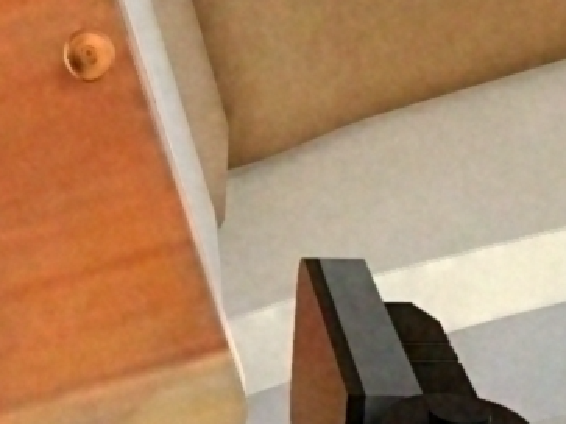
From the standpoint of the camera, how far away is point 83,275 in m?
0.196

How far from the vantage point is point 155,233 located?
0.640 feet

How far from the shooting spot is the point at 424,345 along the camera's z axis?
0.146 meters

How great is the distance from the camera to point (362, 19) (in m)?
0.294

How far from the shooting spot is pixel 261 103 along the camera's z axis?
290mm

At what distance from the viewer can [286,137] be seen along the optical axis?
0.294 metres

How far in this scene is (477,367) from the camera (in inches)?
30.95

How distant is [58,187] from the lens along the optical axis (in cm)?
19.2

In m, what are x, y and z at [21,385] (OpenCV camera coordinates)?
(-0.037, 0.025, 0.200)

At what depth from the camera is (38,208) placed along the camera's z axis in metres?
0.193
